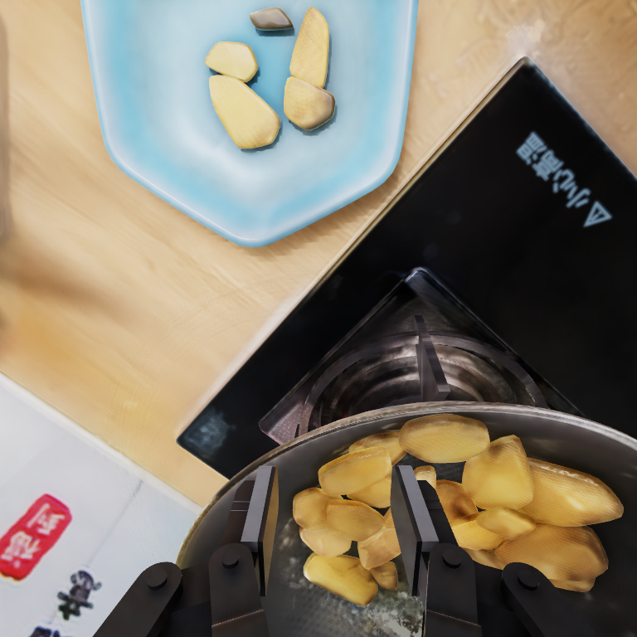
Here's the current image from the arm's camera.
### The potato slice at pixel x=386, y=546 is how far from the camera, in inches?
Around 12.6 in

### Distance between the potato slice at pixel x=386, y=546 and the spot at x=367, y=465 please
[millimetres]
Around 108 mm

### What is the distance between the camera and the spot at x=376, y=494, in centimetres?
Around 29.5 cm

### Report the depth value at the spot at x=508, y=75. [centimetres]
Around 25.0 cm

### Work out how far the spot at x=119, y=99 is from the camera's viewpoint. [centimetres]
Around 25.9 cm

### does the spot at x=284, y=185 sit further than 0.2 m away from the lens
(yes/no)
Yes

